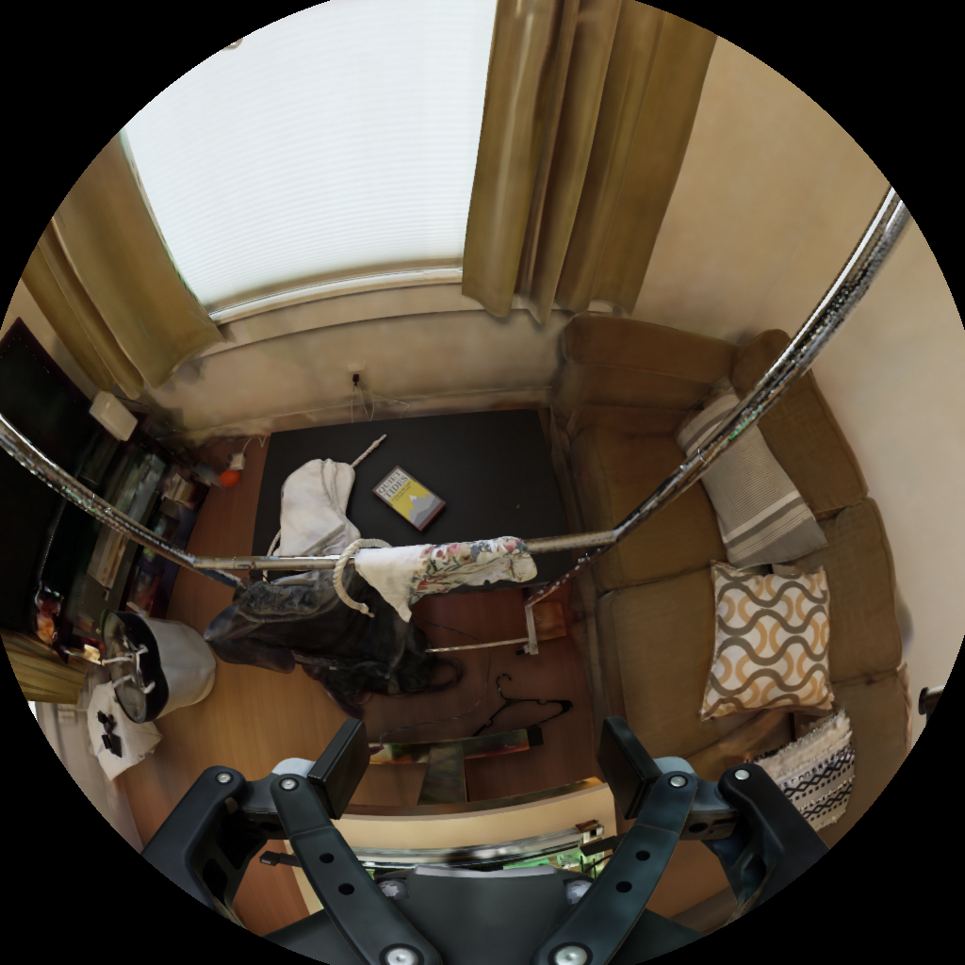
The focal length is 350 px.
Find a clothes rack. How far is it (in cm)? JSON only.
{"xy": [695, 467], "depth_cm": 30.7}
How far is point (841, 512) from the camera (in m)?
0.691
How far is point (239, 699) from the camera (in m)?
0.972
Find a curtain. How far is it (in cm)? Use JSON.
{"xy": [566, 224], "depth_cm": 64.4}
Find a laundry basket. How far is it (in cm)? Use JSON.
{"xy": [145, 652], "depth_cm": 67.2}
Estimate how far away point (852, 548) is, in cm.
61.7
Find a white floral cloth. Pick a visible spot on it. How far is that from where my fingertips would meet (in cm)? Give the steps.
Where the fingertips would meet: at (483, 726), depth ~ 11.3 cm
White floral cloth: at (479, 562), depth ~ 47.7 cm
Ahead = object depth - fingertip depth = 47.7 - 11.3 = 36.4 cm
Right of the fingertips ~ -0.5 cm
Down from the fingertips ~ 1.6 cm
Total distance = sqrt(ahead**2 + right**2 + down**2) = sqrt(36.4**2 + (-0.5)**2 + 1.6**2) = 36.4 cm
